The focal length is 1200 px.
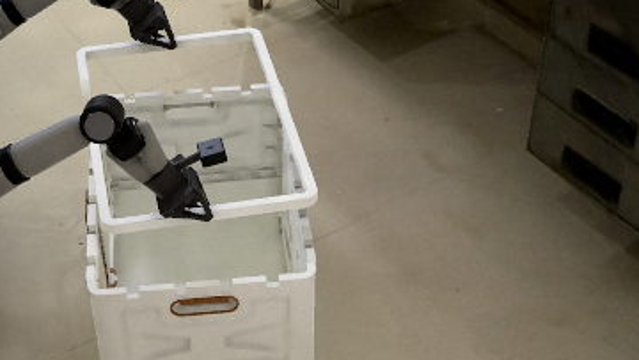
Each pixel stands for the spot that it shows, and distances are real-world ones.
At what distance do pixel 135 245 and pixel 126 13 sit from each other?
47.2 cm

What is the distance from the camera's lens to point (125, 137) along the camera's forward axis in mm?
1843

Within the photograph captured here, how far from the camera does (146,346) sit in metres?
1.99

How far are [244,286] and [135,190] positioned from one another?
582mm

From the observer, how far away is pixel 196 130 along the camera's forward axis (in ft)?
7.73

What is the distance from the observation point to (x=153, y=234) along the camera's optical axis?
7.953 feet

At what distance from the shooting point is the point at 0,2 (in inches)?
85.55

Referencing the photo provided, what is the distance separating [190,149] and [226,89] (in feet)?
0.54

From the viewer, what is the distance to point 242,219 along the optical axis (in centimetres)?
246.3

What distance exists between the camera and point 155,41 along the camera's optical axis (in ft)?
7.59

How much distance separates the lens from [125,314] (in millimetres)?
1929

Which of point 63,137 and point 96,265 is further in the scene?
point 96,265

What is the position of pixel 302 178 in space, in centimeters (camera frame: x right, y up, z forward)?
(-2.9, 0.3, 204.3)

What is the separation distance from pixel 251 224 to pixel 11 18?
63.7cm

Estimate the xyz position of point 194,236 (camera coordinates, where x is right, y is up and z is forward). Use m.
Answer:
(-0.254, -0.115, 2.422)

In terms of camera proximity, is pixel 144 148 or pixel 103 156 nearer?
pixel 144 148

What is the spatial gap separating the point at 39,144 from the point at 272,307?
462 mm

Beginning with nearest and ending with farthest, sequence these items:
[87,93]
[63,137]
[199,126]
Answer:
1. [63,137]
2. [87,93]
3. [199,126]

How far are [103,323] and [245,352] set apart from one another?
0.826 ft

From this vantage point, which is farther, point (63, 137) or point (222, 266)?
point (222, 266)

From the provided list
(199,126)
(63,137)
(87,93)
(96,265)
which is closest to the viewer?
(63,137)

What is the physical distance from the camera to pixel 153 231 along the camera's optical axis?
2432mm

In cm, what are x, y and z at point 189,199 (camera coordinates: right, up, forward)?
(-20.6, -3.1, 187.8)
